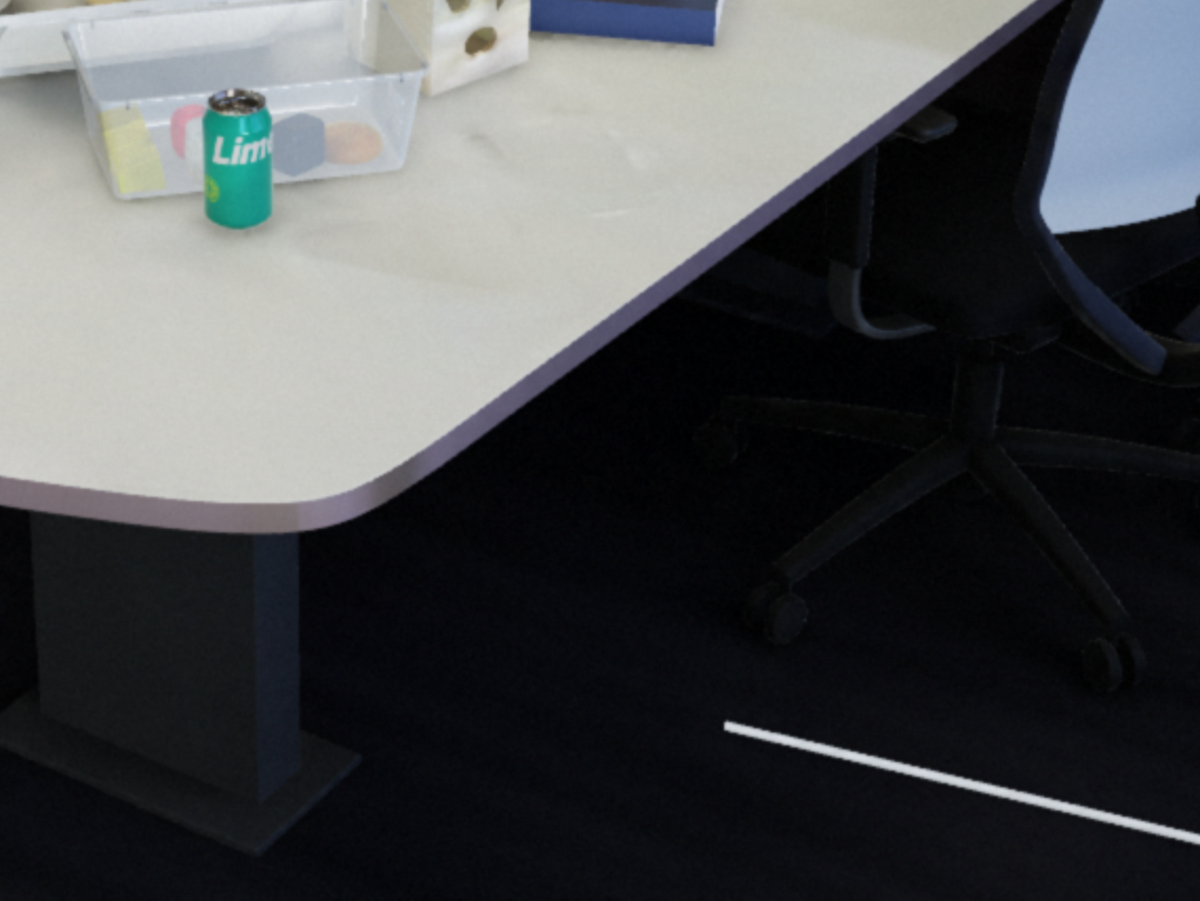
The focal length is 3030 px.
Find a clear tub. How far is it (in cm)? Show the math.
Location: (327, 57)
Endpoints: (84, 112), (429, 75)
Size in pixels = √((429 - 84)² + (112 - 75)²) = 347 px
Real size ≈ 32.7 cm
Distance from the camera = focal length · real size / size in pixels = 3030 · 32.7 / 347 = 285.5 cm
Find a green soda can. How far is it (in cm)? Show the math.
Location: (228, 182)
Endpoints: (237, 88), (237, 231)
Size in pixels = 231 - 88 = 143 px
Real size ≈ 13.2 cm
Distance from the camera = focal length · real size / size in pixels = 3030 · 13.2 / 143 = 279.7 cm
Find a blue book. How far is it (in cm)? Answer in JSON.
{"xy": [596, 3], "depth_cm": 320.8}
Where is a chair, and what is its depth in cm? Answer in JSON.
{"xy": [1112, 116], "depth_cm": 323.5}
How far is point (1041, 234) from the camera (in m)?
3.235
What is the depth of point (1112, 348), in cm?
344.3
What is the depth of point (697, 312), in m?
4.256
